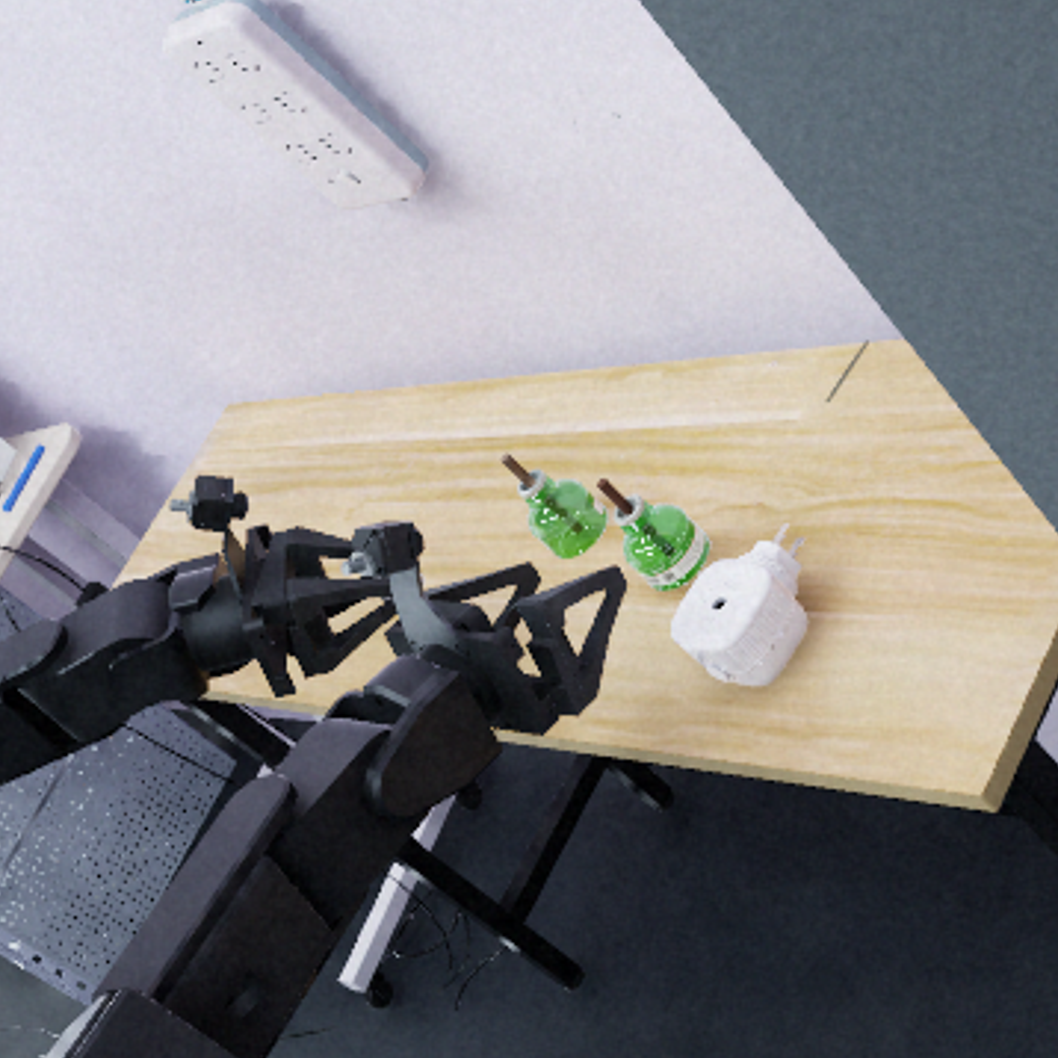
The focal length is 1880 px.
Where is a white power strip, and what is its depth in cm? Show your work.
Pixel: (326, 131)
Edge pixels: (192, 9), (407, 198)
Apparent size = sqrt((407 - 192)**2 + (198 - 9)**2) = 286 px
Real size ~ 18.1 cm
Distance = focal length * real size / apparent size = 1880 * 18.1 / 286 = 119.0 cm
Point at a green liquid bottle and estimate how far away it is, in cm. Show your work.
Pixel: (554, 521)
Edge pixels: (504, 455), (593, 545)
Apparent size = sqrt((593 - 504)**2 + (545 - 455)**2) = 127 px
Real size ~ 8.5 cm
Distance = focal length * real size / apparent size = 1880 * 8.5 / 127 = 125.8 cm
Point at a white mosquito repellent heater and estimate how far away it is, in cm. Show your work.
Pixel: (752, 589)
Edge pixels: (703, 665), (797, 561)
Apparent size = sqrt((797 - 703)**2 + (665 - 561)**2) = 140 px
Real size ~ 8.0 cm
Distance = focal length * real size / apparent size = 1880 * 8.0 / 140 = 107.4 cm
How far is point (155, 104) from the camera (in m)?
1.36
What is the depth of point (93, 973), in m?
2.63
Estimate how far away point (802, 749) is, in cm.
100.6
